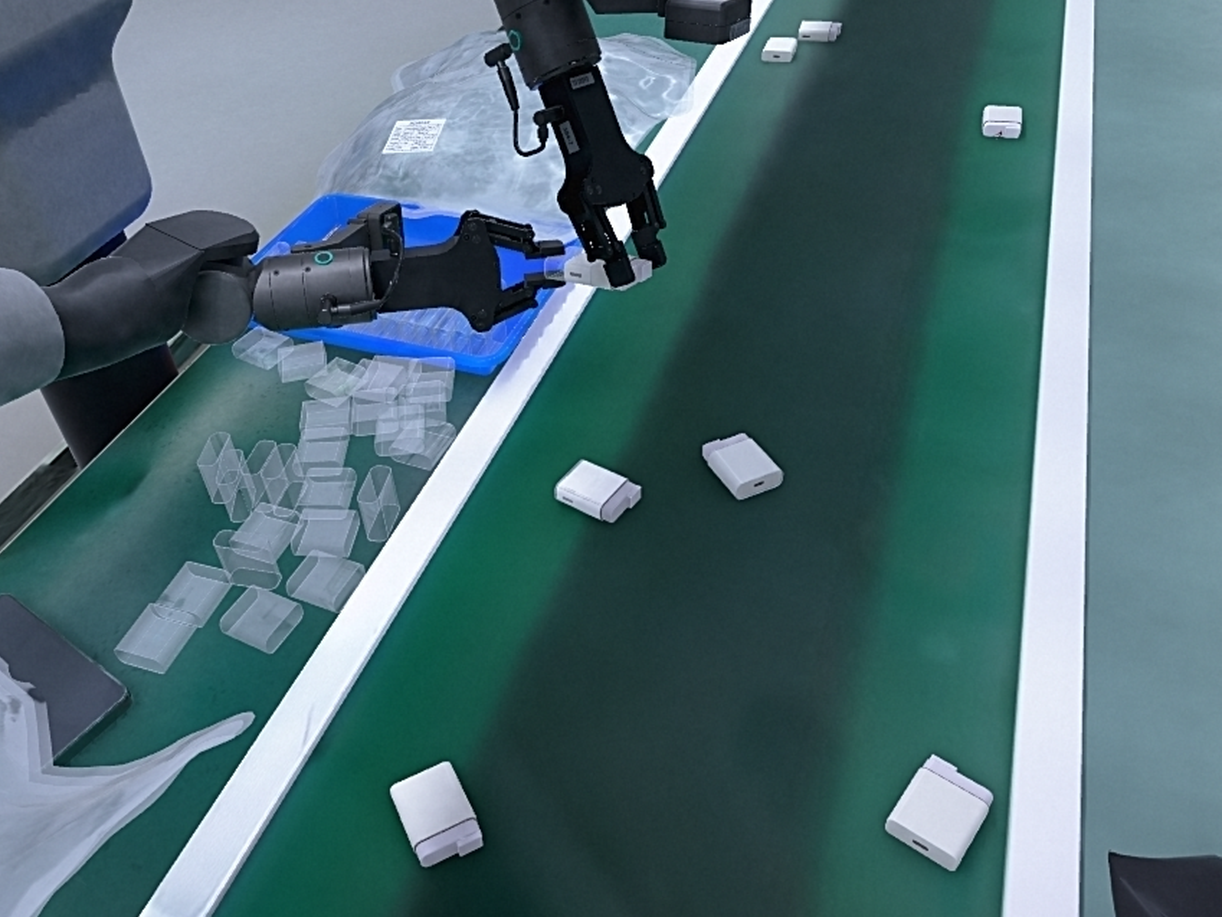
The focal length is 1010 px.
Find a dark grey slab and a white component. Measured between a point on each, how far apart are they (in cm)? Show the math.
Dark grey slab: at (16, 632), depth ~ 73.4 cm
White component: at (949, 822), depth ~ 55.7 cm
Gap across the image ~ 60.2 cm
Depth gap = 73.4 - 55.7 = 17.7 cm
Straight-line distance = sqrt(gap across the image**2 + depth gap**2) = sqrt(60.2**2 + 17.7**2) = 62.7 cm
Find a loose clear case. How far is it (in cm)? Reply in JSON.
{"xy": [202, 590], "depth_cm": 73.9}
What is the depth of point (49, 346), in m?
0.601
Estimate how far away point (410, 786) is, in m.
0.608
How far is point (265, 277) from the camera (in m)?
0.738
